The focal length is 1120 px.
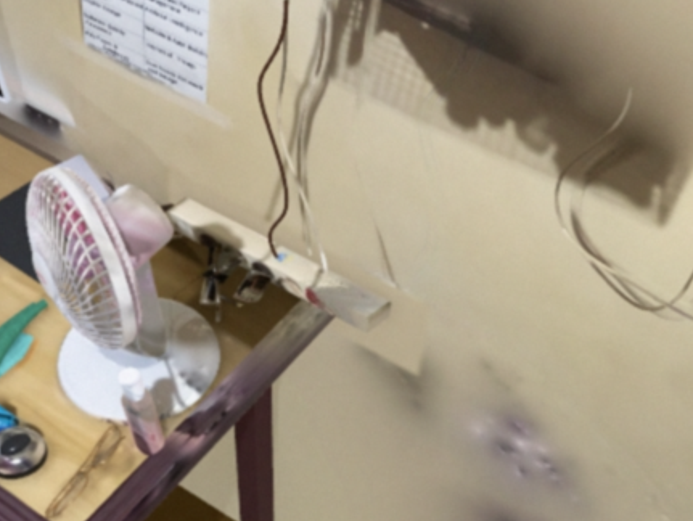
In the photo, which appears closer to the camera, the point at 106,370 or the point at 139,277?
the point at 139,277

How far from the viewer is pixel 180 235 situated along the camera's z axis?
1.644 m

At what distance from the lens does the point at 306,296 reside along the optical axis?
157.7cm

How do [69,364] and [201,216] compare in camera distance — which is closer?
[69,364]

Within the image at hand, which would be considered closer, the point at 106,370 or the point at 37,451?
the point at 37,451

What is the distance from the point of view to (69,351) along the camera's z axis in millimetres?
1509

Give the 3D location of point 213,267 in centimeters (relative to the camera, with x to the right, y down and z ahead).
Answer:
(-19.1, 1.0, 158.9)

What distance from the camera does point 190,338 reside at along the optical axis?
1.531m

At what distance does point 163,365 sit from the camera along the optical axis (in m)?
1.498

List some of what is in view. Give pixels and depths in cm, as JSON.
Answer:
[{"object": "white desk fan", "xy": [161, 344], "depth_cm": 149.8}, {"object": "pink bottle", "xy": [150, 438], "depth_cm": 140.4}, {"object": "gold framed eyeglasses", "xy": [111, 446], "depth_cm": 141.7}, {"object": "power strip", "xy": [319, 285], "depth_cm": 156.0}]

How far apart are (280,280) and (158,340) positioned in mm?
202

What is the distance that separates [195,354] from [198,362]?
0.014 meters

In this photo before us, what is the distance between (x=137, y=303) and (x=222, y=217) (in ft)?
1.204

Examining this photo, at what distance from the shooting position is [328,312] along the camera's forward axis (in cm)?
157.0

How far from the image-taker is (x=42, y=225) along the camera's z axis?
1.291m

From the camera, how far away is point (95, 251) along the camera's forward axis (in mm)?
1337

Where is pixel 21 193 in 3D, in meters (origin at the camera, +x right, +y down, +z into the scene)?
(-0.507, -0.104, 1.731)

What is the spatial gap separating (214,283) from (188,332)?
0.286 ft
